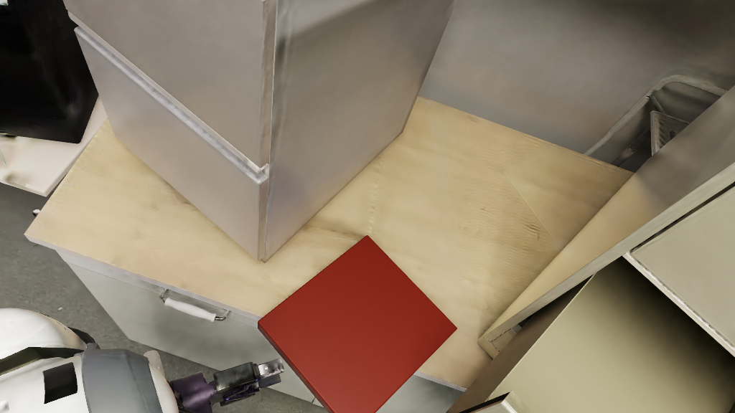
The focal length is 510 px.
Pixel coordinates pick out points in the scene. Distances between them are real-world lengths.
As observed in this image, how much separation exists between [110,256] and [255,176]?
40.1 cm

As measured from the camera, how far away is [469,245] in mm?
1075

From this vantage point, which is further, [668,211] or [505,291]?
[505,291]

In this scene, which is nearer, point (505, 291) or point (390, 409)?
point (505, 291)

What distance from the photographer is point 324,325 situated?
89.3 centimetres

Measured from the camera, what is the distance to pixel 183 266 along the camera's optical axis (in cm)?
93.9

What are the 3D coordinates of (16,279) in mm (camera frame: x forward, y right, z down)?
(1713, -1170, 246)

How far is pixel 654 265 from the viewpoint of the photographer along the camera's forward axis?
0.577 m

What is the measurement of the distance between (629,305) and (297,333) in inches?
23.18

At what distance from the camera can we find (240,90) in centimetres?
56.6

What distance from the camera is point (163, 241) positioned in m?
0.954

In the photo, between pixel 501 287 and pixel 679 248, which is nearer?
pixel 679 248

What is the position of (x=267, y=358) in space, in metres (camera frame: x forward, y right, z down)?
(1.269, -0.247, 0.375)

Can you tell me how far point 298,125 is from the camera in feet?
2.215

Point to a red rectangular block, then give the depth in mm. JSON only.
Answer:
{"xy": [370, 320], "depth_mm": 914}

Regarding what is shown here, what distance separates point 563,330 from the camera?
2.835 ft

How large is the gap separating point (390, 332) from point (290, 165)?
0.363 m

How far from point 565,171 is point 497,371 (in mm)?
675
